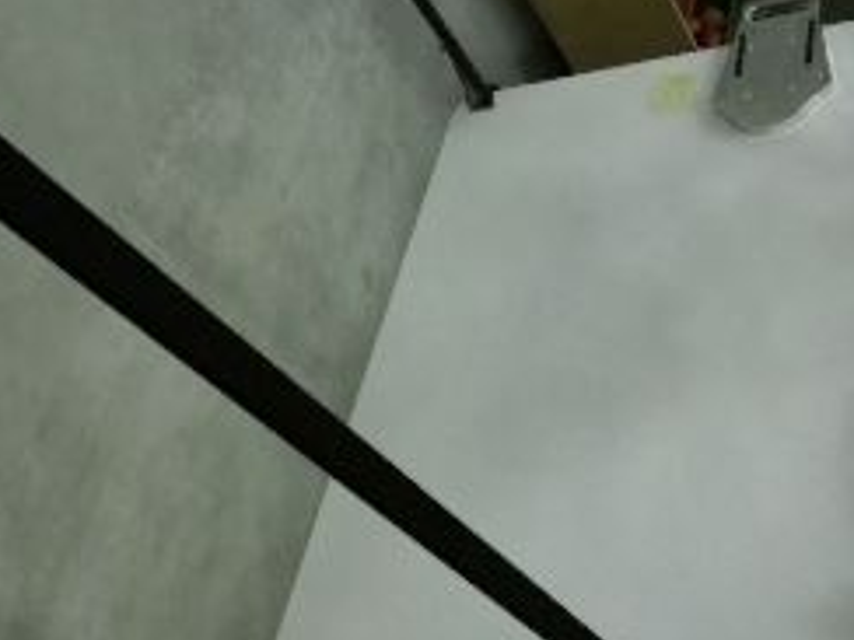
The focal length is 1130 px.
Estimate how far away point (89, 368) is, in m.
1.335
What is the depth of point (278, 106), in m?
1.669
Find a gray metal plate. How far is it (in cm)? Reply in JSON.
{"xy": [789, 50], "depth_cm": 174.1}
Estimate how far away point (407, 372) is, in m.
1.736
